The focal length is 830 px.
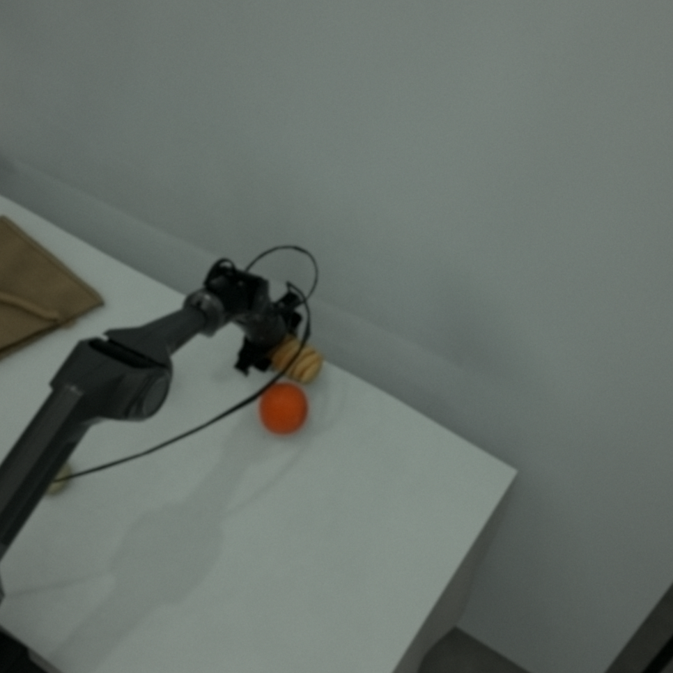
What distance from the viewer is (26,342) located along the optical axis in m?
1.317

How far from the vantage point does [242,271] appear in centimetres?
109.8

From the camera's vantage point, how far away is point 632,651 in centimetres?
191.5

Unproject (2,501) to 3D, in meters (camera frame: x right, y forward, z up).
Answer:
(-0.309, 0.777, -0.153)

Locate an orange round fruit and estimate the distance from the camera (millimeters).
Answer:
[278, 412], 1201 millimeters

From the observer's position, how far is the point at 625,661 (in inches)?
74.58

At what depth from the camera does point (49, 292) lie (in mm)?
1390

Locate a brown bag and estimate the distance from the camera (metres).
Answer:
[7, 299], 1.347 metres

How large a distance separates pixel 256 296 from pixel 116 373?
0.899 ft

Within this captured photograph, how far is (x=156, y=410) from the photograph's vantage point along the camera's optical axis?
0.908 metres

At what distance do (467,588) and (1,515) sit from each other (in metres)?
0.703

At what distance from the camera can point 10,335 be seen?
1306 mm

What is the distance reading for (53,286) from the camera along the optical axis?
4.604 ft

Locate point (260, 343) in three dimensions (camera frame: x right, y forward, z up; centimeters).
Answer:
(-10.9, 121.0, -1.1)

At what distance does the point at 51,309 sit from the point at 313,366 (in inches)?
17.41

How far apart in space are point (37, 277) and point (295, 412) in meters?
0.531
